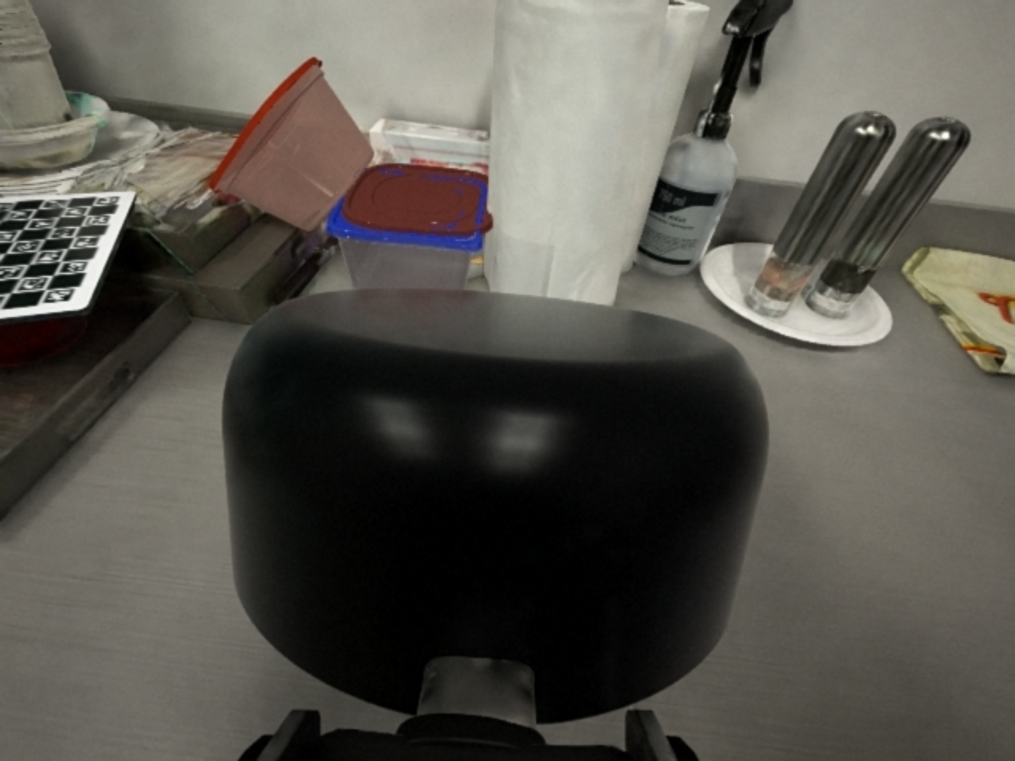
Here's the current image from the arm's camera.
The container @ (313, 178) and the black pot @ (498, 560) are 48 cm apart.
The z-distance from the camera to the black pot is 12 cm.
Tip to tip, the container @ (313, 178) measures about 14 cm.
